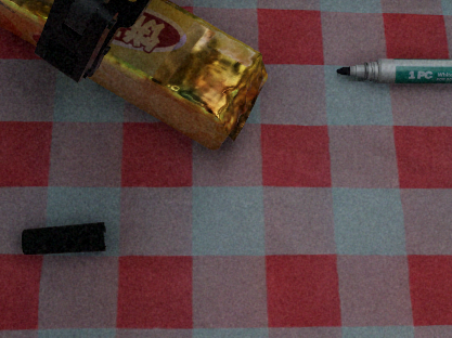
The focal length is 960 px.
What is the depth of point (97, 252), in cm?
52.5
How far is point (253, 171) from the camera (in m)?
0.556
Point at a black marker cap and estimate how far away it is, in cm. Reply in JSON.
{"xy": [50, 242], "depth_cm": 51.4}
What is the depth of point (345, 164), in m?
0.568
